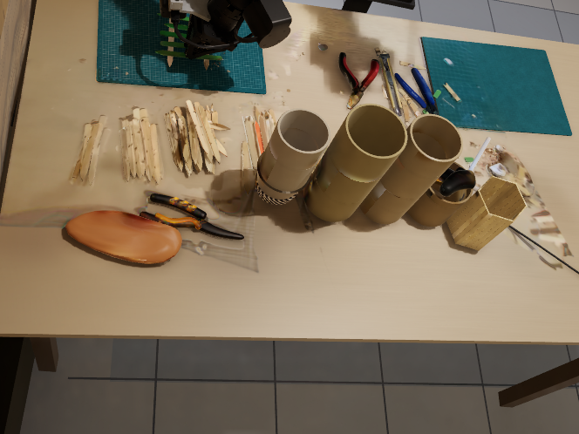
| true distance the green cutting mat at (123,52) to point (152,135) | 0.18 m |
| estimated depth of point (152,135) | 1.13 m |
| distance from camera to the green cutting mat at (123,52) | 1.19 m |
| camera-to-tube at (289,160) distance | 0.99 m |
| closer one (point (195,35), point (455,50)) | point (195,35) |
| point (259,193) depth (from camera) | 1.11 m |
